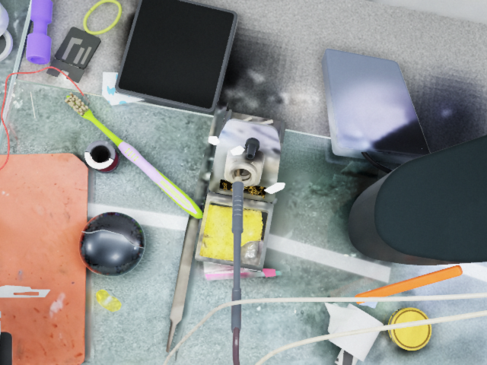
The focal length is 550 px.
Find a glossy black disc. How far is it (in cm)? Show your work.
Position in the image: (98, 233)
Endpoints: (78, 244), (145, 244)
Span in the image = 145 − 78 = 67 px
Physical span ≈ 6.6 cm
Depth = focal length × physical span / span in the image = 550 × 6.6 / 67 = 54.2 cm
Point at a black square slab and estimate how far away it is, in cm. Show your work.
Position in the image: (166, 48)
Endpoints: (127, 41), (227, 65)
Span in the image = √((227 − 127)² + (65 − 41)²) = 103 px
Physical span ≈ 11.4 cm
Depth = focal length × physical span / span in the image = 550 × 11.4 / 103 = 60.9 cm
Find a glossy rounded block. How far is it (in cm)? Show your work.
Position in the image: (391, 121)
Endpoints: (369, 55), (382, 161)
Span in the image = √((382 − 369)² + (161 − 55)²) = 107 px
Physical span ≈ 12.1 cm
Depth = focal length × physical span / span in the image = 550 × 12.1 / 107 = 62.2 cm
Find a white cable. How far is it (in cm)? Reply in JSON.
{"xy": [404, 325], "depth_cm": 34.4}
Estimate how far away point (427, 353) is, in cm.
59.3
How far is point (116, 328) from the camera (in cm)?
57.0
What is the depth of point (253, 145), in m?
0.520
